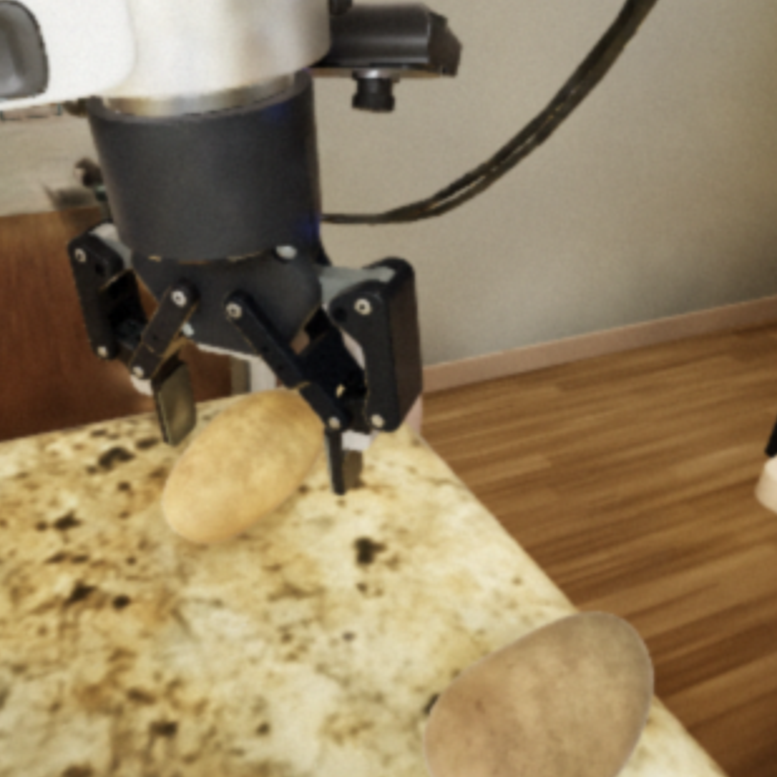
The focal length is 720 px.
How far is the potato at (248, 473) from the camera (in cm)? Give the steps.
Physical size ≈ 4.8 cm
Edges: (203, 428), (278, 504)
Size in pixels = √((278 − 203)² + (504 − 428)²) = 107 px
Depth = focal length × physical size ÷ size in pixels = 720 × 4.8 ÷ 107 = 32.3 cm
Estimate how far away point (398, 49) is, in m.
0.258
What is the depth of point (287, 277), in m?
0.249
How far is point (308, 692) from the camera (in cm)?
25.1
